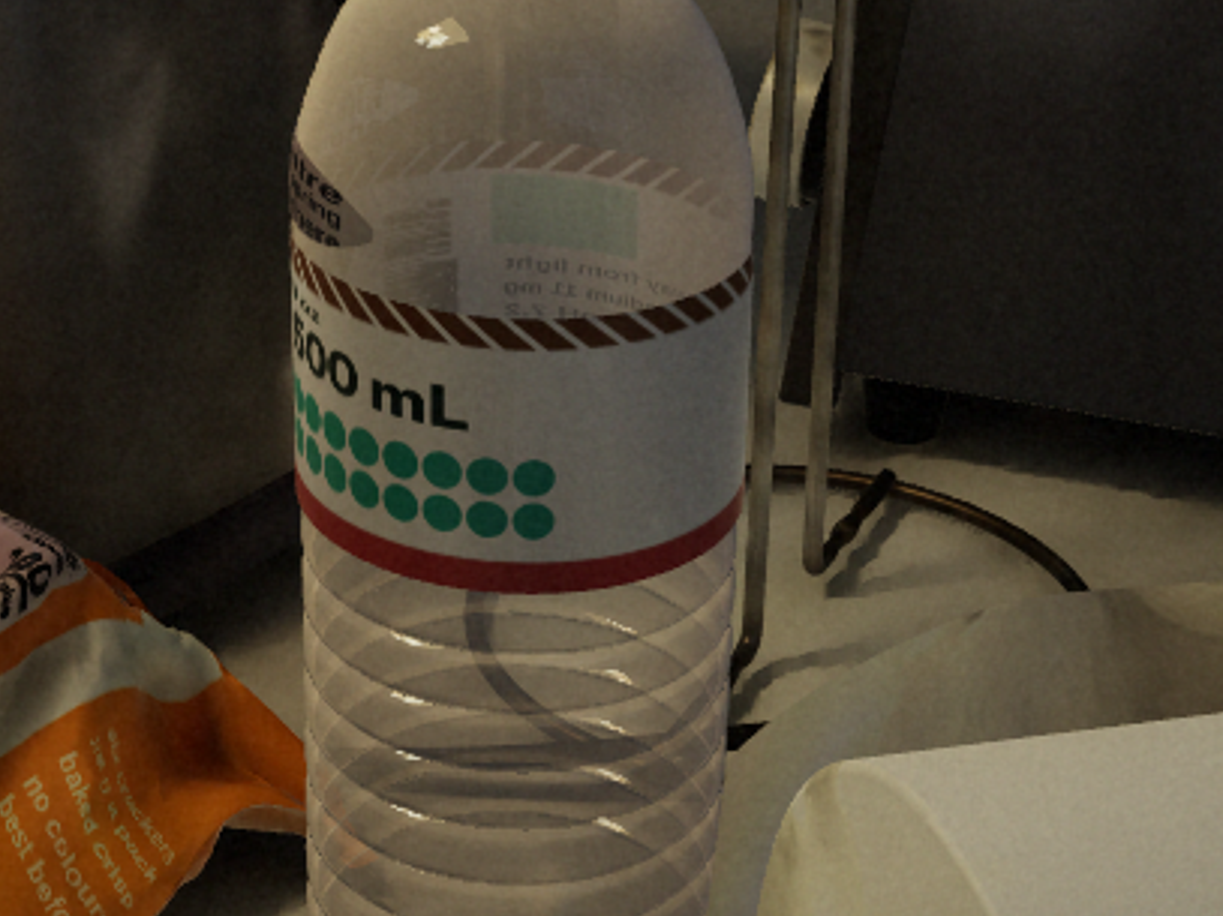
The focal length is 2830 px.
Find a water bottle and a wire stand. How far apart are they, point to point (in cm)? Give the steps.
Water bottle: at (521, 614), depth ≈ 37.6 cm
Wire stand: at (776, 175), depth ≈ 50.2 cm
Offset in the image plane ≈ 7.7 cm
Depth offset = 50.2 - 37.6 = 12.6 cm
Distance = sqrt(offset in the image plane^2 + depth offset^2) = sqrt(7.7^2 + 12.6^2) = 14.8 cm
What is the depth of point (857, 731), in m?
0.42
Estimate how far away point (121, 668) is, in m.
0.46
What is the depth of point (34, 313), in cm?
49.9
